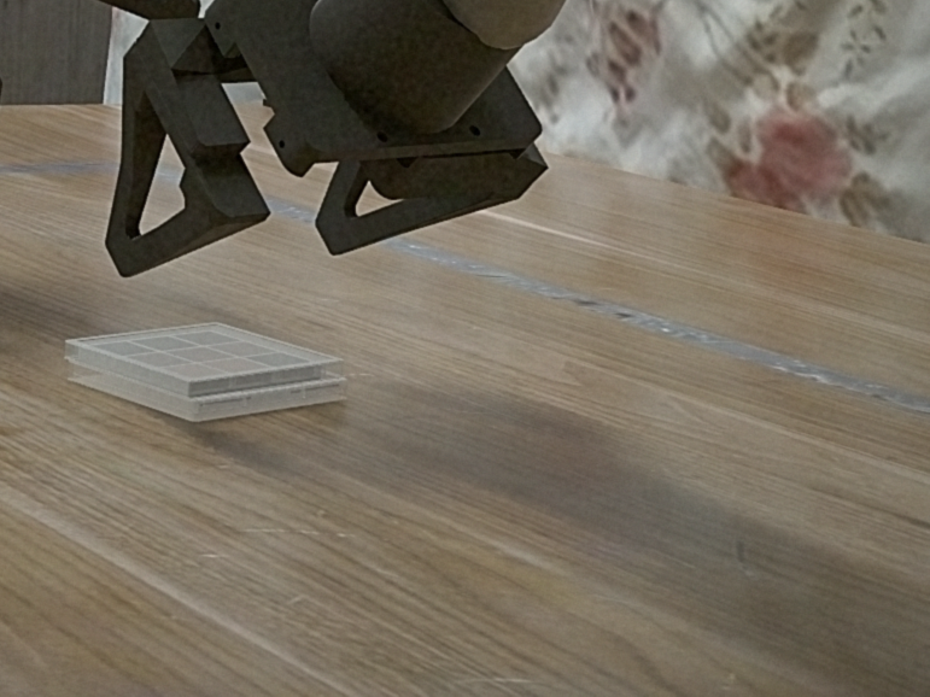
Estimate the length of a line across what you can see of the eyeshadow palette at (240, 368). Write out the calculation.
Physical size ≈ 8.6 cm
Opposite edges: (84, 384), (339, 358)
Size in pixels = √((339 − 84)² + (384 − 358)²) = 256 px
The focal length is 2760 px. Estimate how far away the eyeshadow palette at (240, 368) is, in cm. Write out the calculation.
Distance = focal length × physical size ÷ size in pixels = 2760 × 8.6 ÷ 256 = 92.7 cm
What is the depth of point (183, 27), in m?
0.839
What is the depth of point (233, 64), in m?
0.847
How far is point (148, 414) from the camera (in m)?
0.881
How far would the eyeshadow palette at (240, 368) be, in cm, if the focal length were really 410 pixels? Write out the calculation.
Distance = focal length × physical size ÷ size in pixels = 410 × 8.6 ÷ 256 = 13.8 cm
